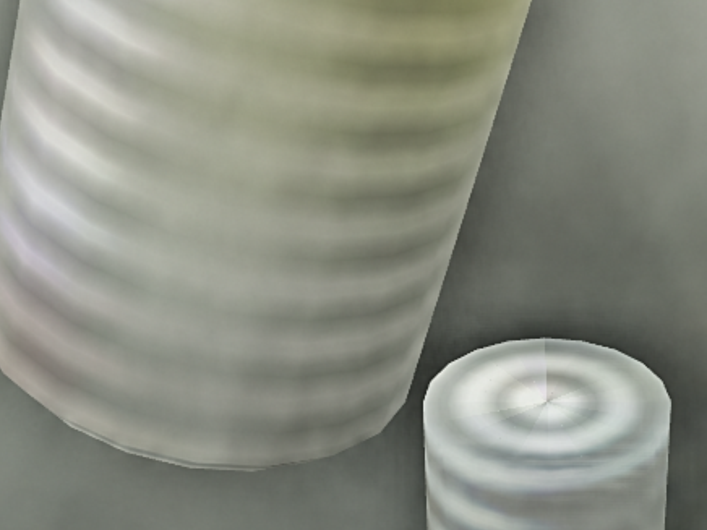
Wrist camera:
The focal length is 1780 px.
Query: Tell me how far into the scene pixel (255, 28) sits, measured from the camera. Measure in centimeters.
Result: 9.4
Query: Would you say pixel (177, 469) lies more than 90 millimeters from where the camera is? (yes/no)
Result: yes
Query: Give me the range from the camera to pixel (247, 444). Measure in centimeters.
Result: 10.7
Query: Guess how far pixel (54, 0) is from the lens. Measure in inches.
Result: 3.9
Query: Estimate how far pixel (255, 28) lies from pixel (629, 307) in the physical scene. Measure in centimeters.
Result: 4.9
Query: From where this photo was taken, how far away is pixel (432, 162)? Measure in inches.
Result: 4.0
